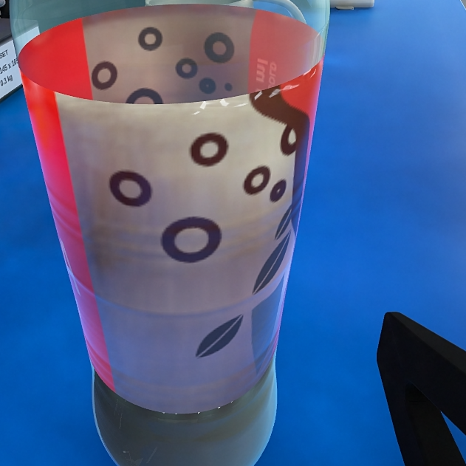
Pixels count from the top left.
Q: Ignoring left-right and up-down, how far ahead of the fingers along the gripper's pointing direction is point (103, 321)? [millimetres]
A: 6 millimetres
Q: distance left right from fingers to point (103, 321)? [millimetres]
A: 19 millimetres left
